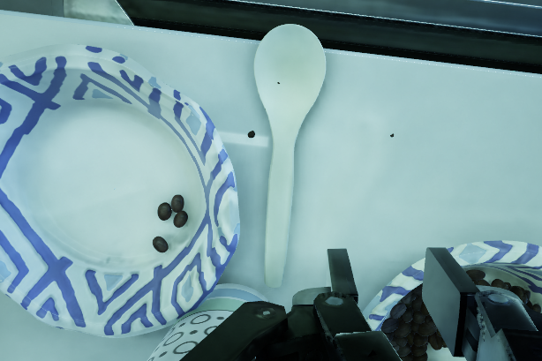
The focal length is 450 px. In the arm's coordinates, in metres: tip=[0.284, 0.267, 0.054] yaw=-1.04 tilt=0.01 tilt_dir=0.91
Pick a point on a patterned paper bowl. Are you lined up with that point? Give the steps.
Patterned paper bowl: at (53, 184)
Spot straight below the gripper: (351, 199)
Gap right in the image ~ -0.172 m
Gap up in the image ~ 0.009 m
Image right, in the arm's axes = (cos(yaw), sin(yaw)) = (cos(-1.04), sin(-1.04)) = (0.506, -0.862)
Image up, in the arm's axes = (-sin(yaw), cos(yaw)) = (0.862, 0.506)
Move = gap right * image right + gap up * image up = -0.172 * (0.506, -0.862) + 0.009 * (0.862, 0.506) = (-0.079, 0.153) m
New position = tip + move = (0.284, 0.267) + (-0.079, 0.153) = (0.205, 0.420) m
Distance to move = sqrt((-0.079)**2 + 0.153**2) = 0.172 m
Lined up (within 0.02 m)? 0.172 >= 0.02, so no
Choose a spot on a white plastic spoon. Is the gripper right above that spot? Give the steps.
White plastic spoon: at (296, 77)
Spot straight below the gripper: (351, 199)
Gap right in the image ~ -0.033 m
Gap up in the image ~ 0.068 m
Image right, in the arm's axes = (cos(yaw), sin(yaw)) = (cos(-1.04), sin(-1.04)) = (0.506, -0.862)
Image up, in the arm's axes = (-sin(yaw), cos(yaw)) = (0.862, 0.506)
Move = gap right * image right + gap up * image up = -0.033 * (0.506, -0.862) + 0.068 * (0.862, 0.506) = (0.042, 0.063) m
New position = tip + move = (0.284, 0.267) + (0.042, 0.063) = (0.326, 0.330) m
Distance to move = sqrt(0.042**2 + 0.063**2) = 0.076 m
Lined up (within 0.02 m)? 0.076 >= 0.02, so no
